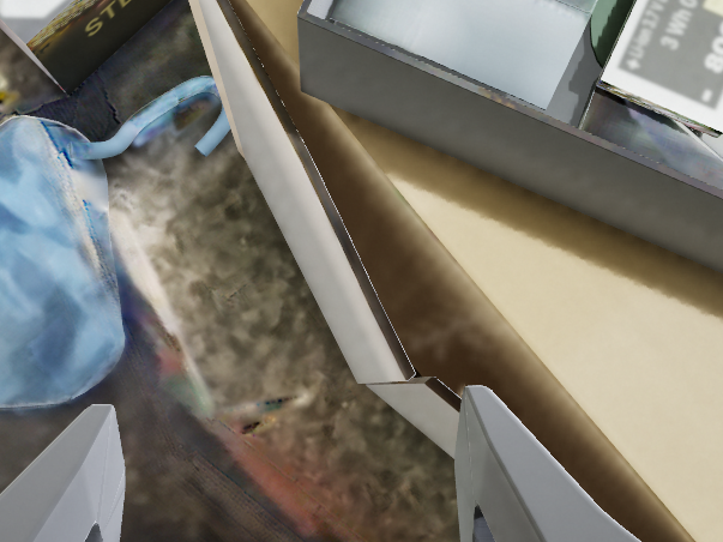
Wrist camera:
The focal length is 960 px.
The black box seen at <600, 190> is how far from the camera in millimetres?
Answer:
The black box seen at <600, 190> is at a depth of 237 mm.
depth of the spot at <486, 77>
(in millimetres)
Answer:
The distance between the camera and the spot at <486, 77> comes out to 236 mm.
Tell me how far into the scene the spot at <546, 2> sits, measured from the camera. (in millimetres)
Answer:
The depth of the spot at <546, 2> is 238 mm.
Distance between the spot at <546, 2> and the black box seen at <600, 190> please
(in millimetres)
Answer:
The spot at <546, 2> and the black box seen at <600, 190> sit about 48 mm from each other.
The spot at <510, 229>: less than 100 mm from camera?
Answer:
no
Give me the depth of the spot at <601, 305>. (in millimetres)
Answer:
In this image, the depth of the spot at <601, 305> is roughly 260 mm.
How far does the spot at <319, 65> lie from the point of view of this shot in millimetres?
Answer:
In camera coordinates, the spot at <319, 65> has a depth of 235 mm.
